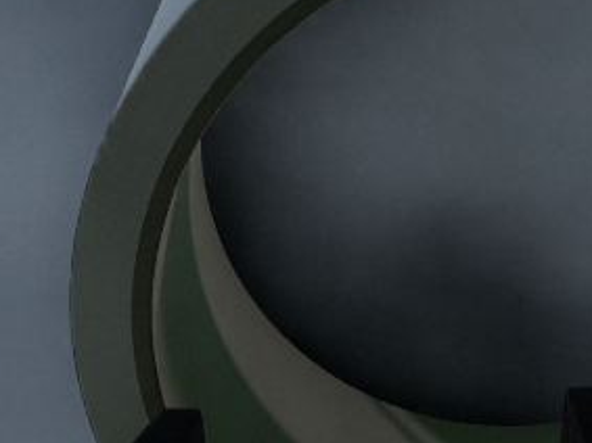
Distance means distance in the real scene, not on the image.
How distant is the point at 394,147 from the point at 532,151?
1.6cm

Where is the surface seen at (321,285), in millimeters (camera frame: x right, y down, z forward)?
(3, 8, 187)

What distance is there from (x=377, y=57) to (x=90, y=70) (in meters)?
0.033

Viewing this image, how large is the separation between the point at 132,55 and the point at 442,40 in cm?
3.6

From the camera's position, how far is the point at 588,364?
0.190m

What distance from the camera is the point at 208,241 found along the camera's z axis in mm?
177

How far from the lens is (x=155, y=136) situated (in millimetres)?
129

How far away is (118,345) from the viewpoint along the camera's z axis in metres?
0.138

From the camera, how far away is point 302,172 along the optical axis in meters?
0.181

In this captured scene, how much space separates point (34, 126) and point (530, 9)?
0.060 meters

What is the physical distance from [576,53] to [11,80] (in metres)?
0.066

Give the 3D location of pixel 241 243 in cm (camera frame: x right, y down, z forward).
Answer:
(-0.7, 0.3, 18.5)

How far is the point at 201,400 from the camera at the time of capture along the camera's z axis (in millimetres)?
154

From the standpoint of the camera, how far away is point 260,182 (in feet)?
0.596

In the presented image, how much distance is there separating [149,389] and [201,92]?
1.16 inches

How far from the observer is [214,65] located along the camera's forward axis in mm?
126

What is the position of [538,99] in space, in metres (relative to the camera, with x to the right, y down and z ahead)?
(0.028, -0.014, 0.176)

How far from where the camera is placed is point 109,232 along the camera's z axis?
13.3 cm
